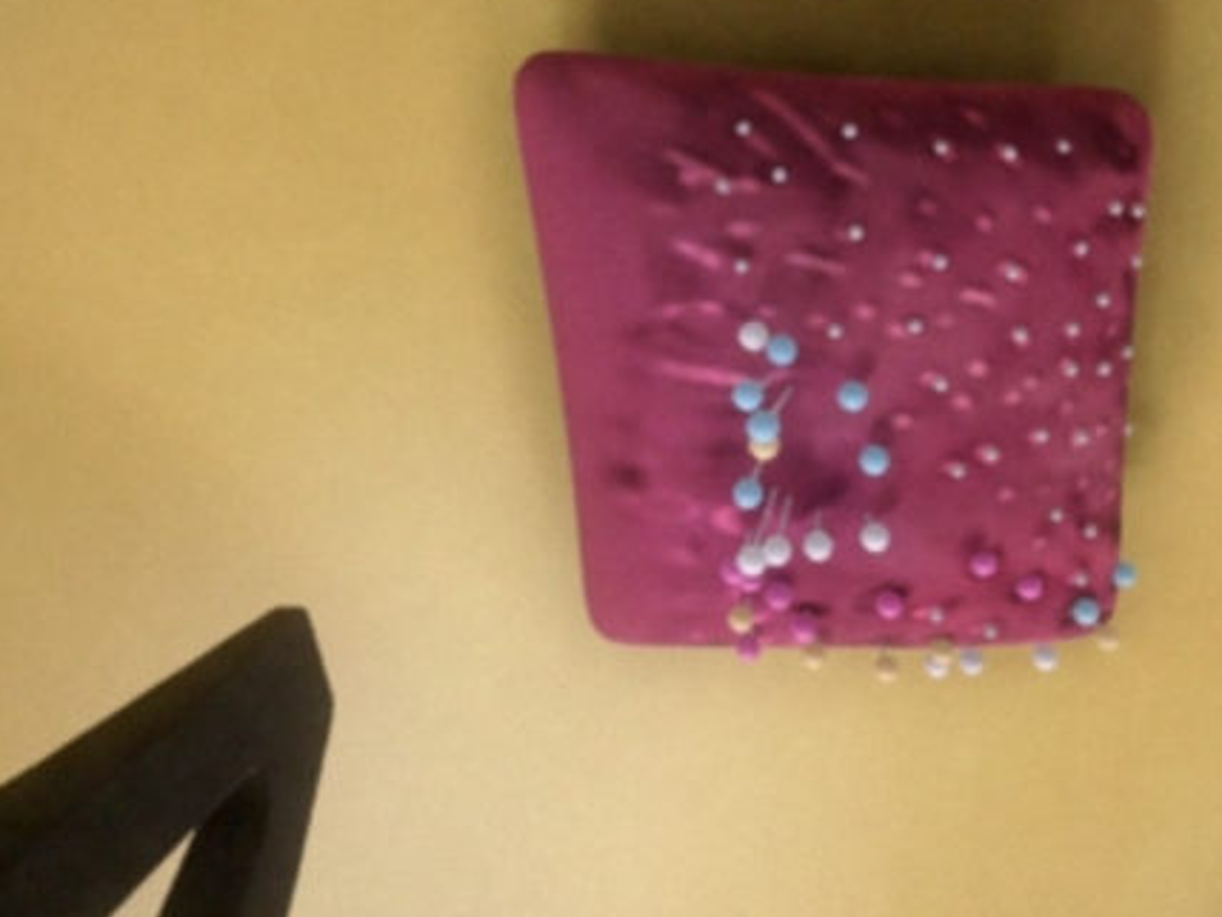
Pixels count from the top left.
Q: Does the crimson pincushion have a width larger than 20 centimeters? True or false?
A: false
